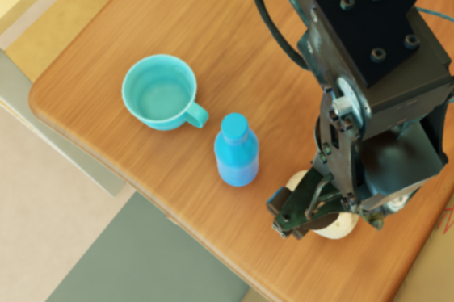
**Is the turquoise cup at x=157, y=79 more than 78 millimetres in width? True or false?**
false

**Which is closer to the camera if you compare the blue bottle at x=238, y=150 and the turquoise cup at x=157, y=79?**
The closer one is the blue bottle.

